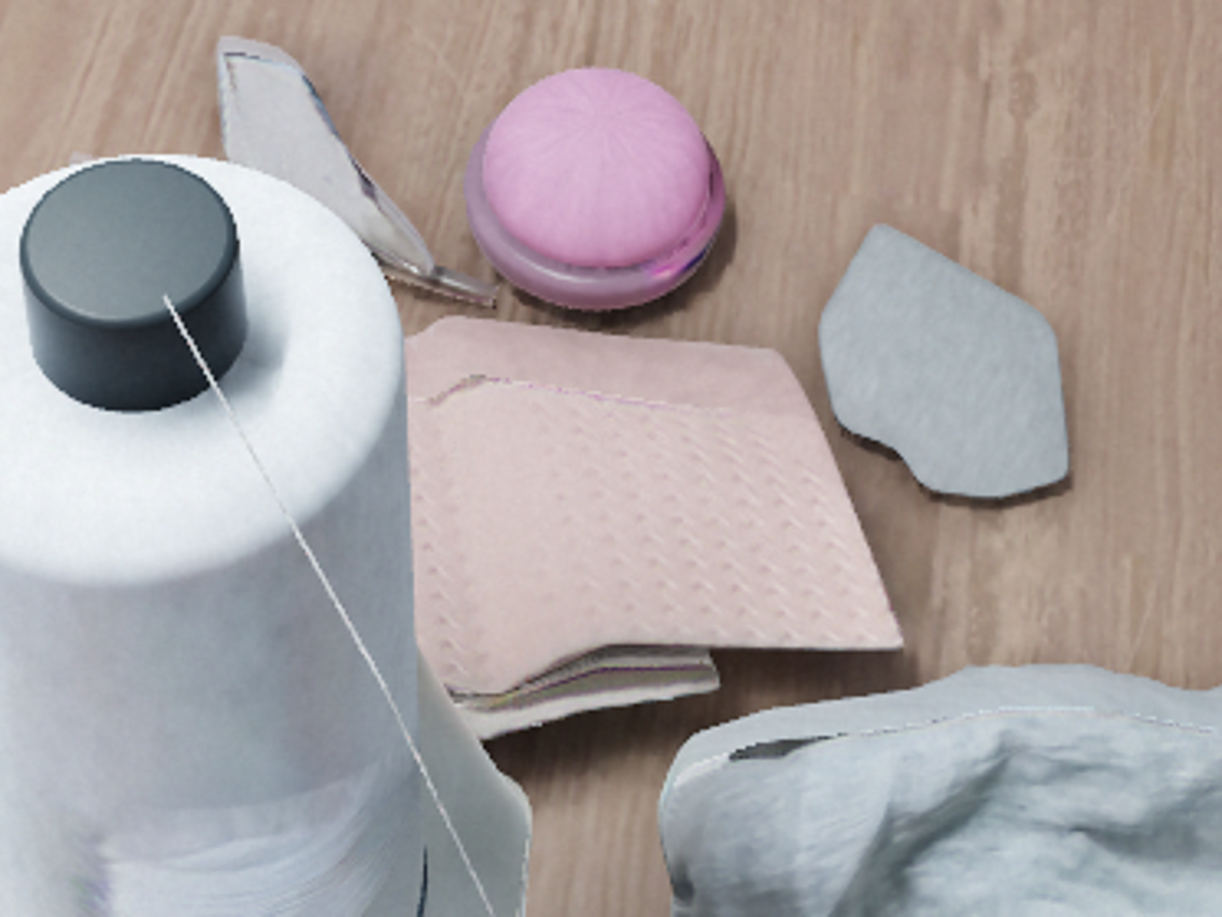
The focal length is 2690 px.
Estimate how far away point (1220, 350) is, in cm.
70.6
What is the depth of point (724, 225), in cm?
72.0
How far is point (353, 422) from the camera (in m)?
0.23
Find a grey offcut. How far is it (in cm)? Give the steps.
Location: (924, 399)
Endpoints: (825, 308), (1067, 447)
Span in the image = sqrt((1067 - 825)^2 + (447 - 308)^2) = 279 px
Actual span ≈ 7.1 cm
Depth = focal length * actual span / span in the image = 2690 * 7.1 / 279 = 68.5 cm
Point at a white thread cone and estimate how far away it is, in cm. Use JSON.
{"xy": [251, 728], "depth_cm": 24.3}
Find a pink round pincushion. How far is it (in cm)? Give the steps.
Location: (625, 225)
Endpoints: (507, 105), (683, 280)
Span in the image = sqrt((683 - 507)^2 + (280 - 105)^2) = 248 px
Actual span ≈ 6.4 cm
Depth = focal length * actual span / span in the image = 2690 * 6.4 / 248 = 69.4 cm
